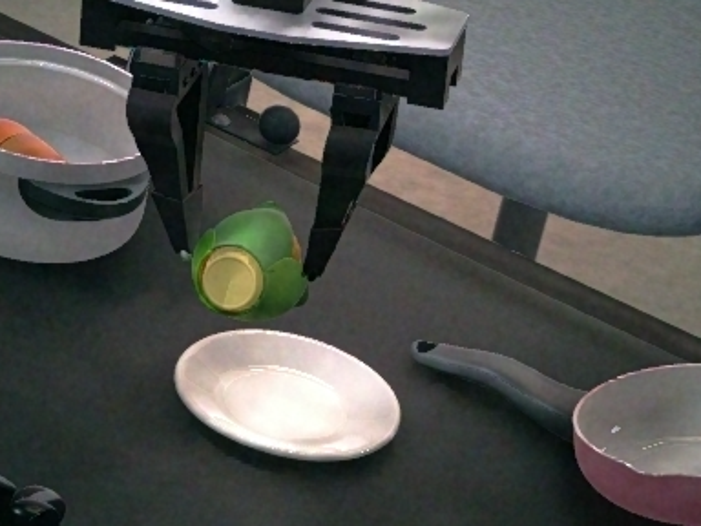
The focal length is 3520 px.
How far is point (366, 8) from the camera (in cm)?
139.1
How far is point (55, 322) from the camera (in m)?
1.543
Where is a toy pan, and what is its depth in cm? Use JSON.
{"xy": [678, 461], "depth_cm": 154.0}
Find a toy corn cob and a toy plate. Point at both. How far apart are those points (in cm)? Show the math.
Toy corn cob: pixel (265, 249), depth ≈ 140.9 cm
Toy plate: pixel (258, 411), depth ≈ 150.8 cm
Gap in the image plane ≈ 6.9 cm
Depth gap = 150.8 - 140.9 = 9.9 cm
Straight-line distance = √(gap in the image plane² + depth gap²) = √(6.9² + 9.9²) = 12.1 cm
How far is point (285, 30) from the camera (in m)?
1.364
